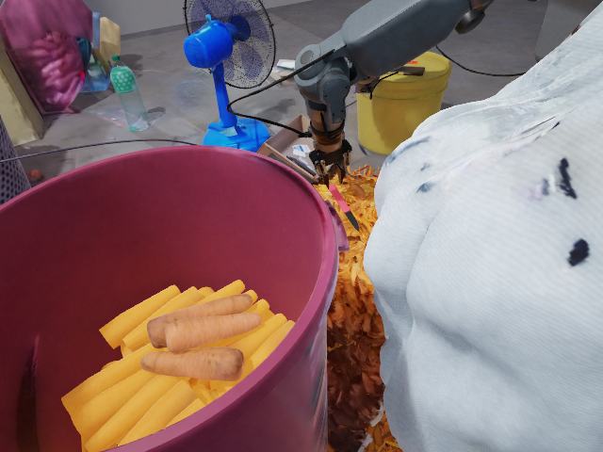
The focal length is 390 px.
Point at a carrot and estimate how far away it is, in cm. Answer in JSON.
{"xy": [203, 359], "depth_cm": 53.1}
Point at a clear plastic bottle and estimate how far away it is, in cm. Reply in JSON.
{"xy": [128, 104], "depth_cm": 175.8}
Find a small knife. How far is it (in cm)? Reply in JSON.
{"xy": [350, 215], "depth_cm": 91.2}
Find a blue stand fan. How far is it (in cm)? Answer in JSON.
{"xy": [202, 48], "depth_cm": 131.8}
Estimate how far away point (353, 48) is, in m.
0.617
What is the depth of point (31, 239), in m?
0.530
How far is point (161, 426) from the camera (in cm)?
51.0
